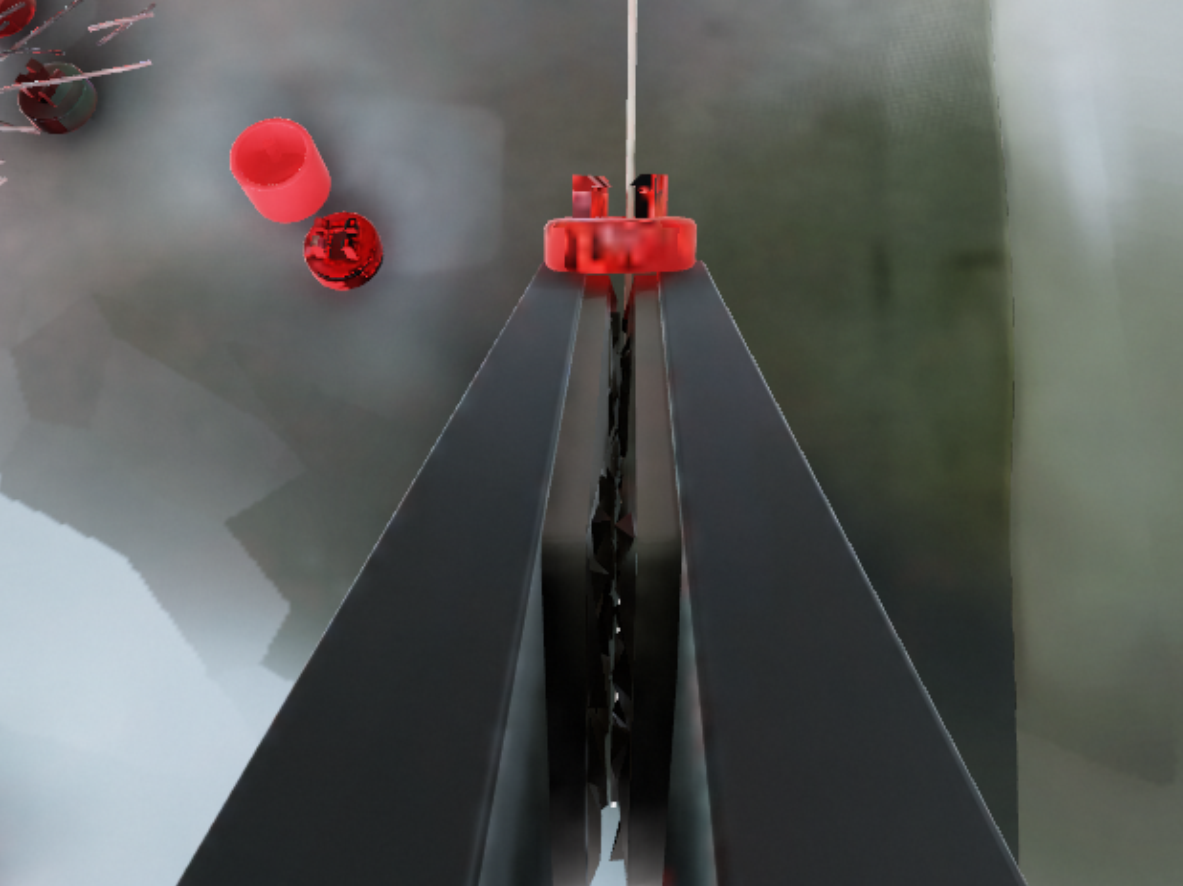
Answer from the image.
Question: Can you estimate how wide the hollow red cylinder located at x=299, y=175 actually is? Tell me briefly.
Answer: Probably around 1.4 centimeters.

